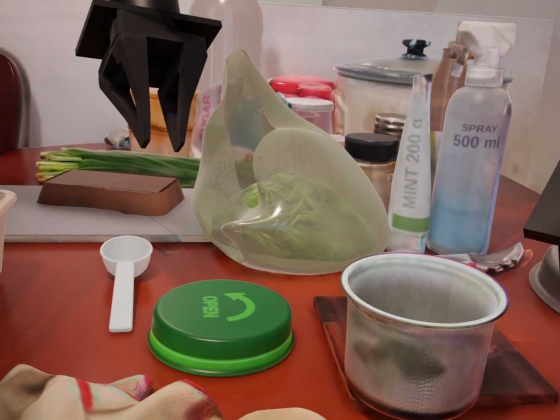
In the comparison between the green screw lid near (207, 346) and the white plastic scoop near (129, 254), the closer to the camera is the green screw lid.
In the comparison between the round container near (445, 306) and the brown block near (78, 188), the closer to the camera is the round container.
In the comparison between the light blue bottle near (455, 205) and point (204, 409), the closer to the camera is point (204, 409).
